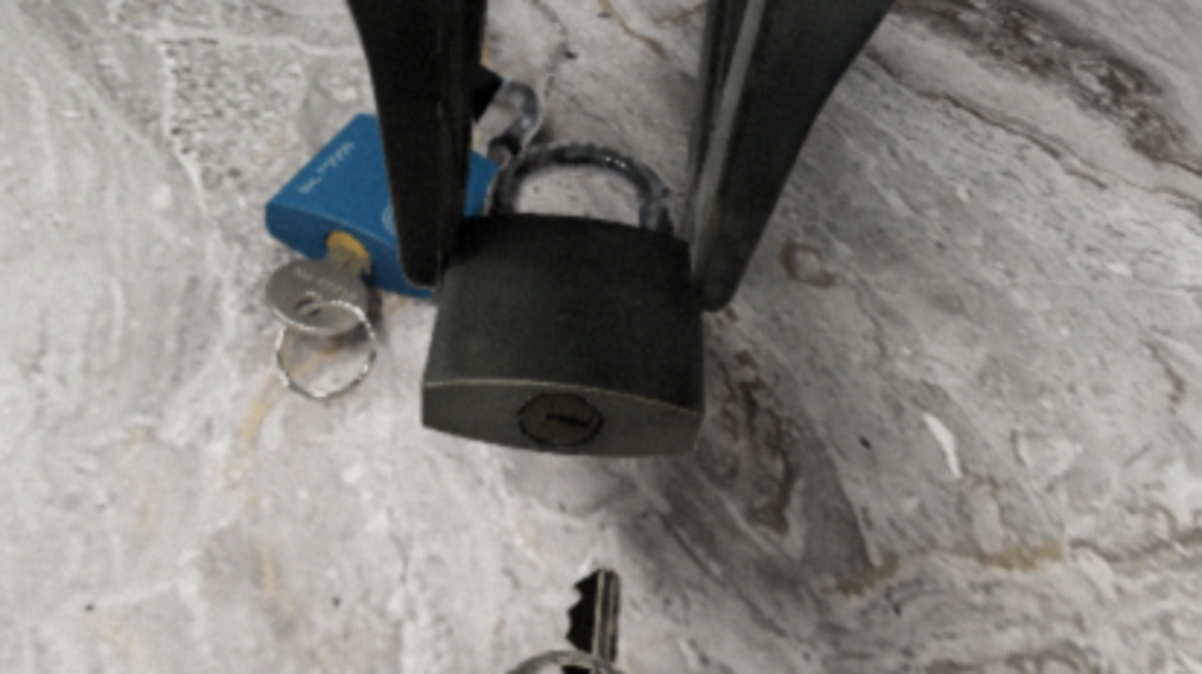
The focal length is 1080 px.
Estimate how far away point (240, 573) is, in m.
0.171
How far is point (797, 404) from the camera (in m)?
0.212
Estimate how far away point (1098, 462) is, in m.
0.213
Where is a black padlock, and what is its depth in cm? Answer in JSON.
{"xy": [555, 374], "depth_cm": 12.0}
